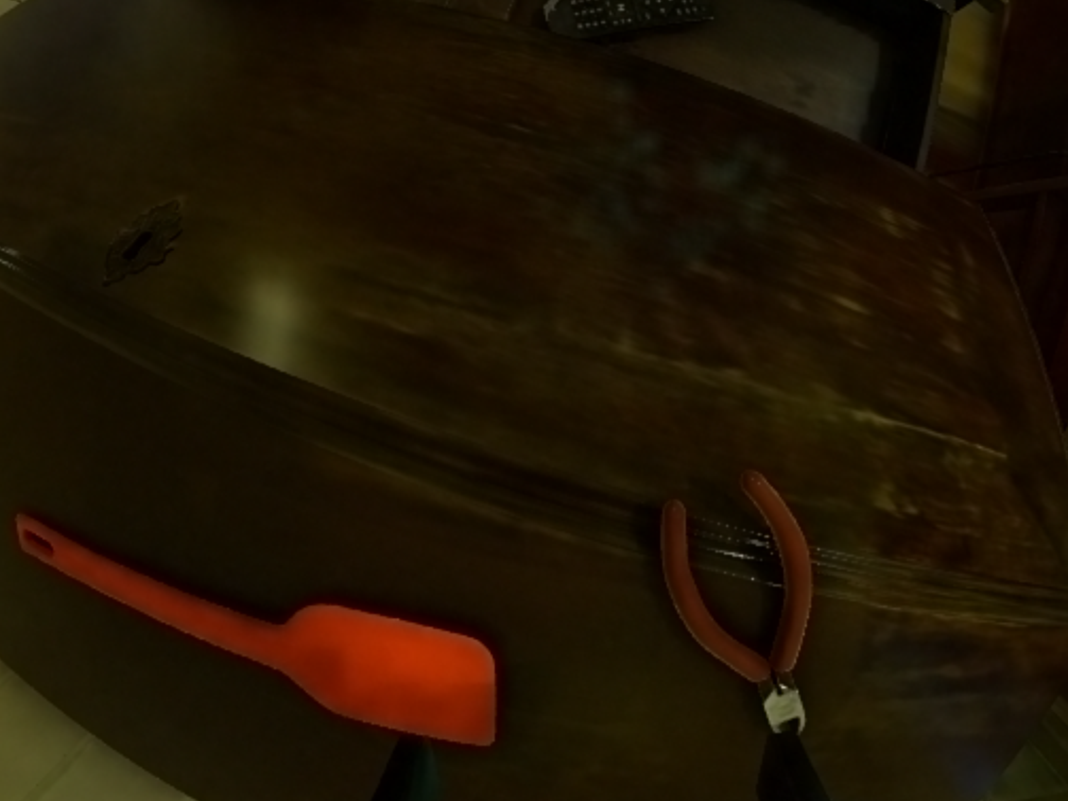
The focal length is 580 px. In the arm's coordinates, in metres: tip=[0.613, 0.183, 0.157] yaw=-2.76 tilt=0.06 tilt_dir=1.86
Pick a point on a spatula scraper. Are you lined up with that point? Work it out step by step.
Spatula scraper: pixel (432, 676)
Spot straight below the gripper: (595, 602)
Offset right in the image ≈ -0.060 m
Offset up in the image ≈ -0.031 m
Image right, in the arm's axes = (cos(yaw), sin(yaw)) = (cos(-2.76), sin(-2.76)) = (-0.928, -0.372)
Image up, in the arm's axes = (-sin(yaw), cos(yaw)) = (0.372, -0.928)
Move = offset right * image right + offset up * image up = -0.060 * (-0.928, -0.372) + (-0.031) * (0.372, -0.928) = (0.044, 0.051) m
Target = tip + move = (0.613, 0.183) + (0.044, 0.051) = (0.657, 0.234) m
Length of the move = sqrt(0.044^2 + 0.051^2) = 0.067 m
Lined up (within 0.02 m)? 0.067 >= 0.02, so no
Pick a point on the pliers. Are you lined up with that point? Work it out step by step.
Pliers: pixel (784, 700)
Spot straight below the gripper: (595, 602)
Offset right in the image ≈ 0.073 m
Offset up in the image ≈ -0.044 m
Image right, in the arm's axes = (cos(yaw), sin(yaw)) = (cos(-2.76), sin(-2.76)) = (-0.928, -0.372)
Image up, in the arm's axes = (-sin(yaw), cos(yaw)) = (0.372, -0.928)
Move = offset right * image right + offset up * image up = 0.073 * (-0.928, -0.372) + (-0.044) * (0.372, -0.928) = (-0.084, 0.014) m
Target = tip + move = (0.613, 0.183) + (-0.084, 0.014) = (0.529, 0.197) m
Length of the move = sqrt((-0.084)^2 + 0.014^2) = 0.085 m
Lined up (within 0.02 m)? 0.085 >= 0.02, so no
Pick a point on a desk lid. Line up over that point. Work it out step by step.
Desk lid: pixel (597, 283)
Spot straight below the gripper: (595, 602)
Offset right in the image ≈ 0.002 m
Offset up in the image ≈ 0.109 m
Image right, in the arm's axes = (cos(yaw), sin(yaw)) = (cos(-2.76), sin(-2.76)) = (-0.928, -0.372)
Image up, in the arm's axes = (-sin(yaw), cos(yaw)) = (0.372, -0.928)
Move = offset right * image right + offset up * image up = 0.002 * (-0.928, -0.372) + 0.109 * (0.372, -0.928) = (0.039, -0.102) m
Target = tip + move = (0.613, 0.183) + (0.039, -0.102) = (0.652, 0.081) m
Length of the move = sqrt(0.039^2 + (-0.102)^2) = 0.109 m
Already lined up (within 0.02 m)? 0.109 >= 0.02, so no
